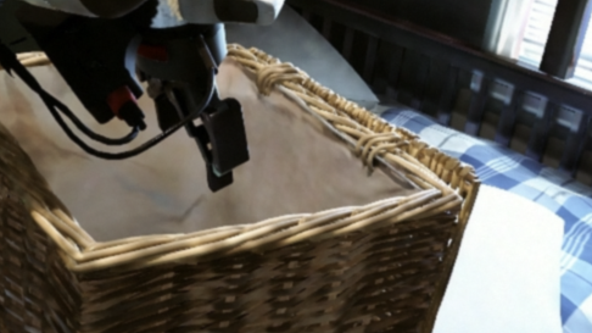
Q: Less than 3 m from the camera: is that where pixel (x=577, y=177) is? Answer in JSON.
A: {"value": true}
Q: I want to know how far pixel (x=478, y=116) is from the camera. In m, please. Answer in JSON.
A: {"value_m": 2.195}
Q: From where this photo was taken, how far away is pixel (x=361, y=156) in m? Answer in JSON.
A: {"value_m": 0.680}
